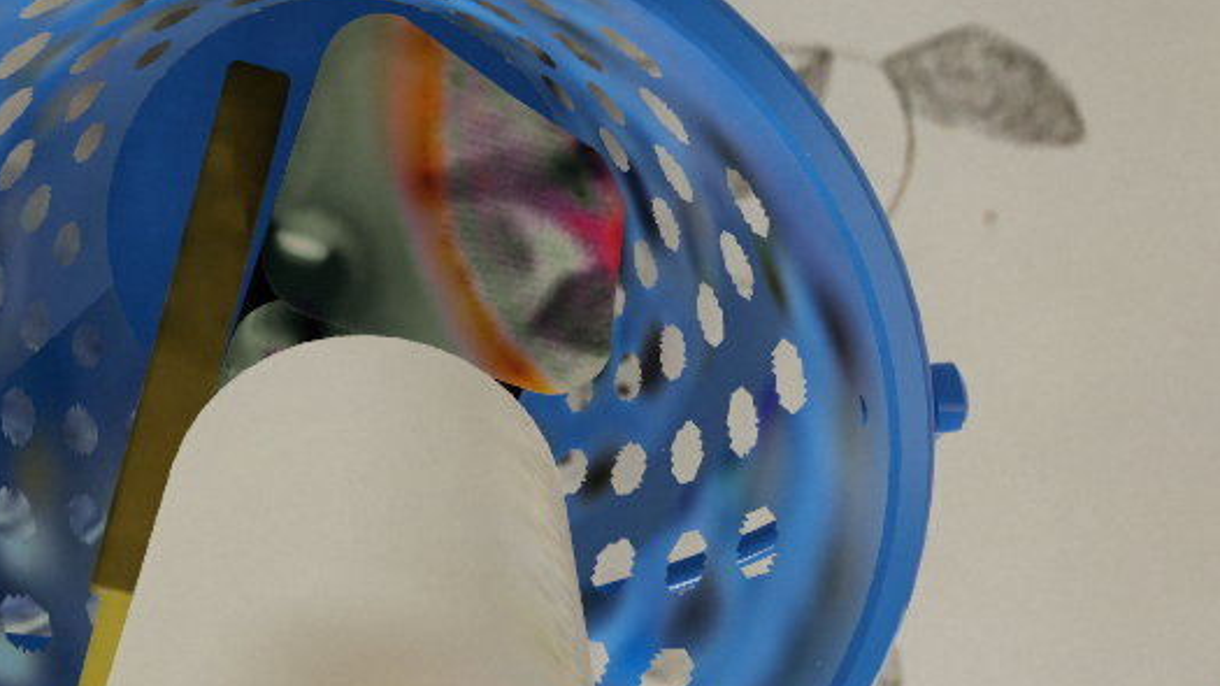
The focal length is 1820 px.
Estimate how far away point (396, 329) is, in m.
0.266
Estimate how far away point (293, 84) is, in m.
0.286
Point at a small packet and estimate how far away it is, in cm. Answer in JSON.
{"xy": [428, 259], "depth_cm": 26.2}
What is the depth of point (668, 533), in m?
0.256
